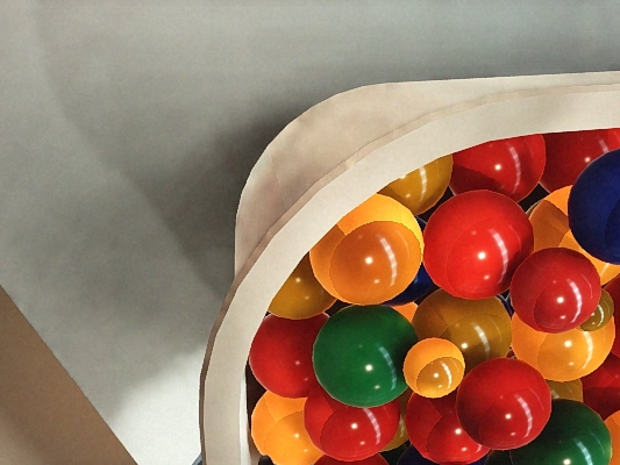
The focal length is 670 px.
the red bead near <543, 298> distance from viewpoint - 9.8 centimetres
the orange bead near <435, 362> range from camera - 10.3 centimetres
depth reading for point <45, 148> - 14.0 centimetres
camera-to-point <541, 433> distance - 11.3 centimetres
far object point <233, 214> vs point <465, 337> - Point <233, 214>
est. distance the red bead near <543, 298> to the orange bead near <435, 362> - 1.9 centimetres
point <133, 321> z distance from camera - 16.4 centimetres
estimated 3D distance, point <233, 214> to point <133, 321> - 3.7 centimetres
